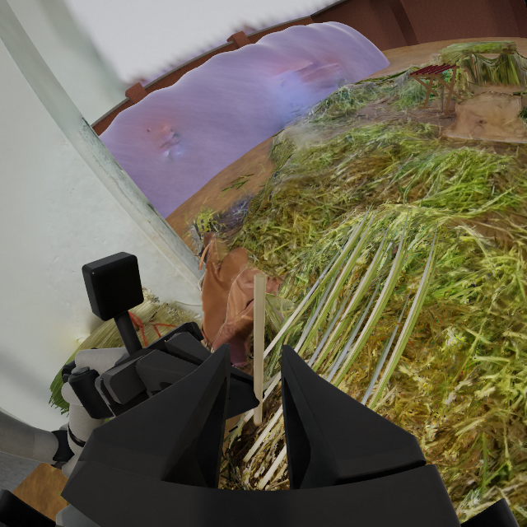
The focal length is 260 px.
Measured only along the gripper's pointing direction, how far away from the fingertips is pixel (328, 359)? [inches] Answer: 6.8
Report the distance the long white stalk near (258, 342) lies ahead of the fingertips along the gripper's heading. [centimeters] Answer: 0.5
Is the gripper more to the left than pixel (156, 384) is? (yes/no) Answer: No.
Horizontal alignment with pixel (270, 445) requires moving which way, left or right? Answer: right
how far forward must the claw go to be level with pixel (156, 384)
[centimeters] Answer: 1.9
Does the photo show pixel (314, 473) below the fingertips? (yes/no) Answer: Yes.
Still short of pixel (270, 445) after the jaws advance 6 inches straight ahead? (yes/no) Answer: No.
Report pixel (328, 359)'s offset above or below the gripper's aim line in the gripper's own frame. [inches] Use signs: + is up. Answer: -6.4
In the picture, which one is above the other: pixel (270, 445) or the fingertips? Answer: The fingertips.
